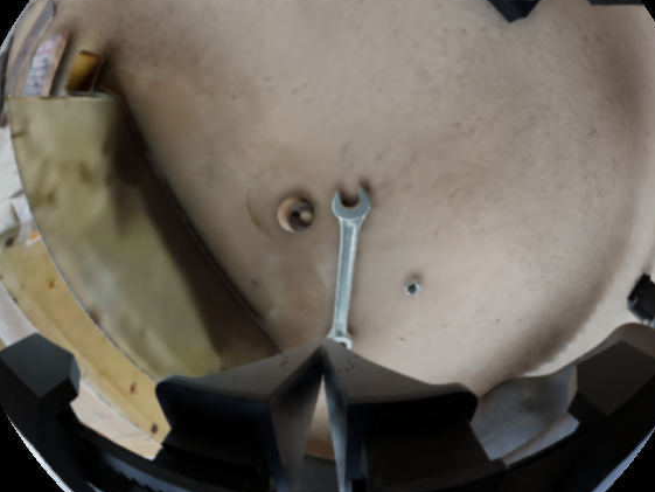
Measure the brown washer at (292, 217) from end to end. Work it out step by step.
Physical size ≈ 2.6 cm
Edge pixels: (283, 227), (309, 201)
Size in pixels = sqrt((309 - 283)^2 + (227 - 201)^2) = 37 px
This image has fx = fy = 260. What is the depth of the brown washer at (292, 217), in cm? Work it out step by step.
Depth = focal length * physical size / size in pixels = 260 * 2.6 / 37 = 18.3 cm
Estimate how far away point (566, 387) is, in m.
0.24
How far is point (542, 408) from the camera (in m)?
0.23
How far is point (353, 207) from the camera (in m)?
0.18
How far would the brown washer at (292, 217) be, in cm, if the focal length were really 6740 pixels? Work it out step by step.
Depth = focal length * physical size / size in pixels = 6740 * 2.6 / 37 = 473.6 cm
